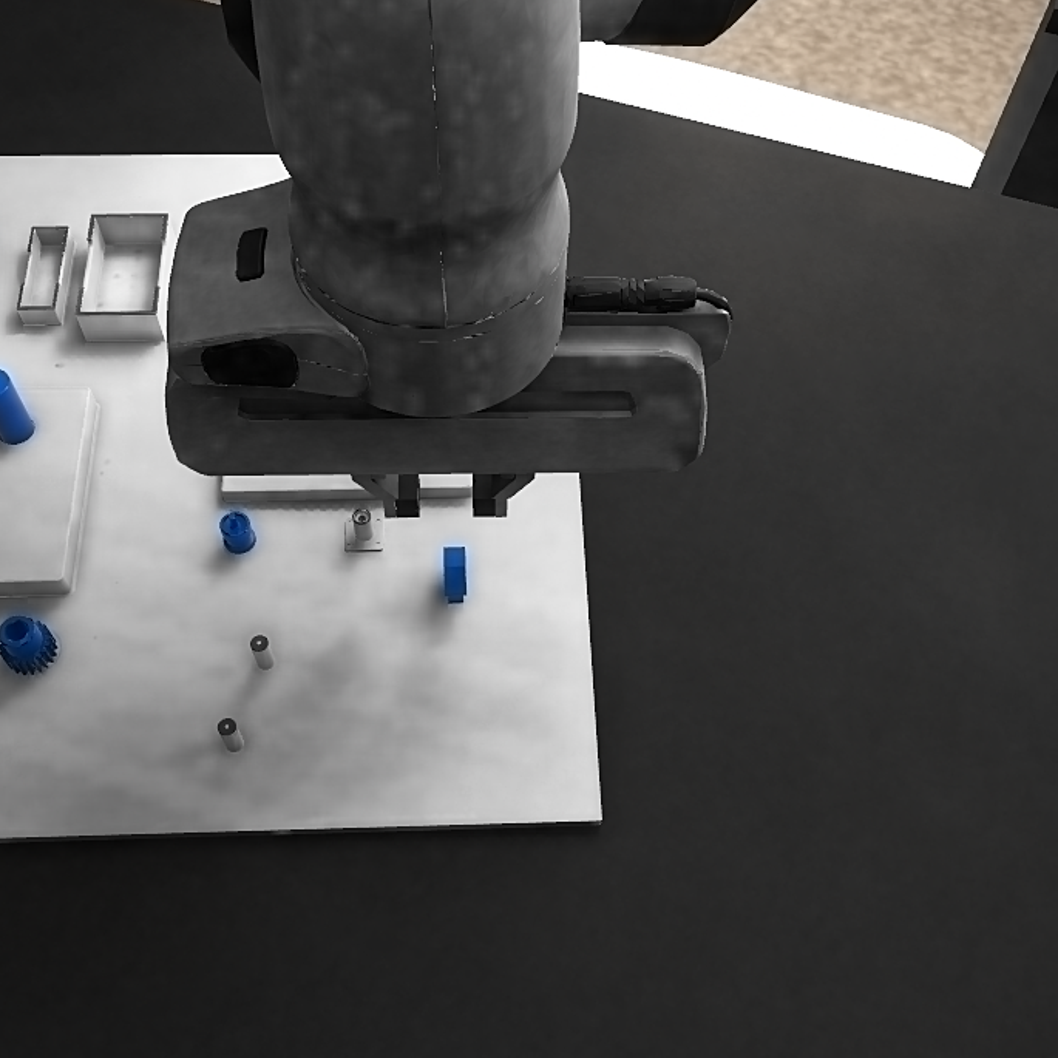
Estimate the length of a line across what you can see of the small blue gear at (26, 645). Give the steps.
Actual span ~ 2.6 cm
Edges: (8, 617), (41, 667)
Apparent span = sqrt((41 - 8)**2 + (667 - 617)**2) = 60 px
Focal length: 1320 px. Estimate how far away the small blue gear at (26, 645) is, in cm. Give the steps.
Depth = focal length * actual span / apparent span = 1320 * 2.6 / 60 = 57.2 cm
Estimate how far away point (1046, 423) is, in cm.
66.0
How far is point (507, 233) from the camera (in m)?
0.38
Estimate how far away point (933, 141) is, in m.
1.42
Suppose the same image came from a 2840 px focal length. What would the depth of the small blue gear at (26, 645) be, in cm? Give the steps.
Depth = focal length * actual span / apparent span = 2840 * 2.6 / 60 = 123.1 cm
